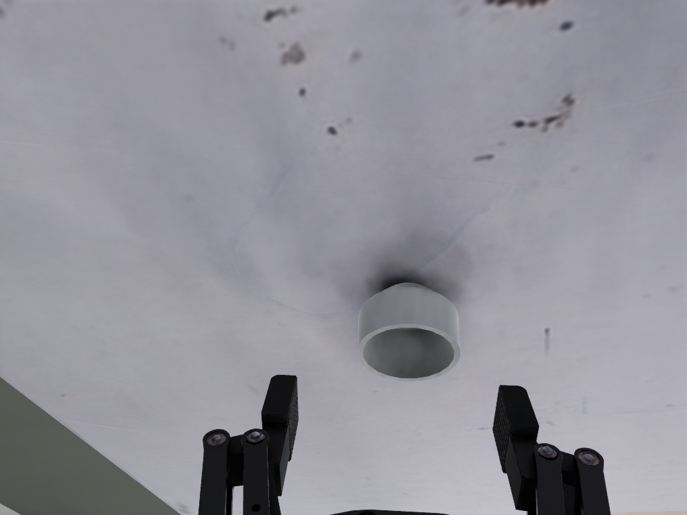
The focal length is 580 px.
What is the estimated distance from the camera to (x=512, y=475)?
157 mm

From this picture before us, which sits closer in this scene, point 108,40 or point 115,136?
point 108,40

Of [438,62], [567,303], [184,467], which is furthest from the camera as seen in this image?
[184,467]

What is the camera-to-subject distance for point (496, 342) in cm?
21.8

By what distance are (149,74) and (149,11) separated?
0.054ft

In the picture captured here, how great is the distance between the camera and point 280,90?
146mm

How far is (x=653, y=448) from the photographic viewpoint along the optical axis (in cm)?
27.0

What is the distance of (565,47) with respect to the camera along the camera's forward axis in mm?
132

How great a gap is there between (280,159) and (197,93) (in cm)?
2.8

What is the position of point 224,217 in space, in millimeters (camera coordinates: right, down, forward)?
(-37, -12, 180)

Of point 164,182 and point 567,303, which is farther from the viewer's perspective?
point 567,303

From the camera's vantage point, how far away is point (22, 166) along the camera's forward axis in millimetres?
170

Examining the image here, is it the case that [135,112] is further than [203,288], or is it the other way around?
[203,288]

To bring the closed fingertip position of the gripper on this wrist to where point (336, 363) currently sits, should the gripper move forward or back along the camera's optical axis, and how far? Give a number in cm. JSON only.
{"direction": "forward", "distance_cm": 5.7}

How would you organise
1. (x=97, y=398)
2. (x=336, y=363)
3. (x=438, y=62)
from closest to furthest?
(x=438, y=62) < (x=336, y=363) < (x=97, y=398)

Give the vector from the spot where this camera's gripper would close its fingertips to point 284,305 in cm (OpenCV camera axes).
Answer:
(-3.8, -2.9, 3.1)

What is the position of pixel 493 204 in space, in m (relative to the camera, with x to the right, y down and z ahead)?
(0.043, -0.015, 0.168)

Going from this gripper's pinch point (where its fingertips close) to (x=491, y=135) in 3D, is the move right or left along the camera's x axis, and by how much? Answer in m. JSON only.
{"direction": "right", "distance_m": 0.022}

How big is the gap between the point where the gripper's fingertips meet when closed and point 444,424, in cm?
9.8

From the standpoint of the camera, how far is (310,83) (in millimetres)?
144

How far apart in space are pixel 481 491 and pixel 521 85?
0.251 metres

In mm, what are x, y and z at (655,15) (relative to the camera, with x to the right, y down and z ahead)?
(67, -52, 126)

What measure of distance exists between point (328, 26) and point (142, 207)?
8.3 centimetres

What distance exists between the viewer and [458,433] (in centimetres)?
27.3

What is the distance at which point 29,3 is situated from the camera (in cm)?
13.3

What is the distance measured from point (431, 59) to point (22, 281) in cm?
16.5

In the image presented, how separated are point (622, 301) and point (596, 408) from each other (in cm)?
7.3
